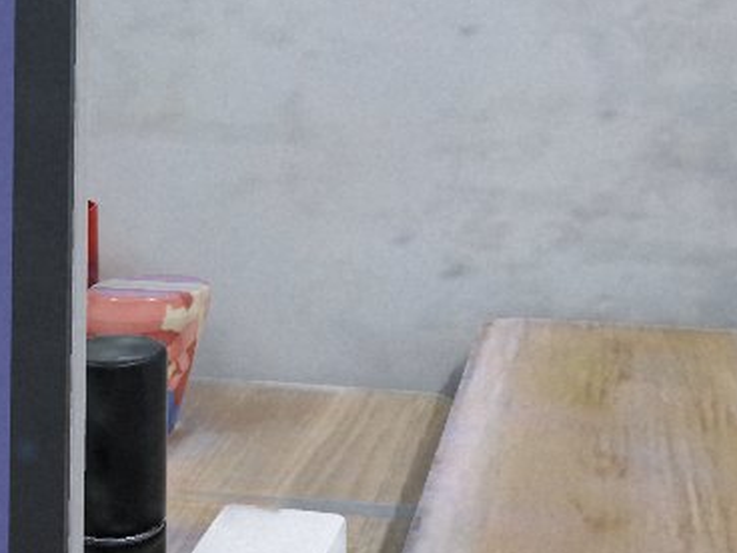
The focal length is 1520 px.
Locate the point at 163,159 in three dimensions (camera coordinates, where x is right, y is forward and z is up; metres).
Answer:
(-0.144, 1.059, 0.082)

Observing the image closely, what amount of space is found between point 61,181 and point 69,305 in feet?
0.09

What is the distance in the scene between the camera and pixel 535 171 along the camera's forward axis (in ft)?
3.34

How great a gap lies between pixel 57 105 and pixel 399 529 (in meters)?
0.53

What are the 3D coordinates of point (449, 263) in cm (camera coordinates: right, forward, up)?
(5.5, 104.1, 0.9)

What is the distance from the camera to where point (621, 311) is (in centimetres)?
102.9

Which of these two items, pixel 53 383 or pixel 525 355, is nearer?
pixel 53 383

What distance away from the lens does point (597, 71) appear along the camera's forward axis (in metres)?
1.00

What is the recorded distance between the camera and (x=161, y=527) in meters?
0.52

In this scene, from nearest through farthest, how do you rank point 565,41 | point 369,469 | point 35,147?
point 35,147, point 369,469, point 565,41

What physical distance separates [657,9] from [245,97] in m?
0.28

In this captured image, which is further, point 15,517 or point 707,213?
point 707,213

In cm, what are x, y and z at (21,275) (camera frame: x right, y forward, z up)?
(-7.5, 32.4, 0.0)

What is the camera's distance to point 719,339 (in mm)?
985

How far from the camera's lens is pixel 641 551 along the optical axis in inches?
25.79

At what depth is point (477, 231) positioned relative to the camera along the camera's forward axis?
1.03 m

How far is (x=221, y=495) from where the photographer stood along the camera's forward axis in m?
0.85

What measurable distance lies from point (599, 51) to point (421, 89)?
11.9 cm

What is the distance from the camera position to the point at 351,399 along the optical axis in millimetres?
1027

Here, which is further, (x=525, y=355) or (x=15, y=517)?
(x=525, y=355)

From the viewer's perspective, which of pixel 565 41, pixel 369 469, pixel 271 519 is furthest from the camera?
pixel 565 41

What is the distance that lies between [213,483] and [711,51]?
0.42m

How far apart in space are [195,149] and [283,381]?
0.575 ft
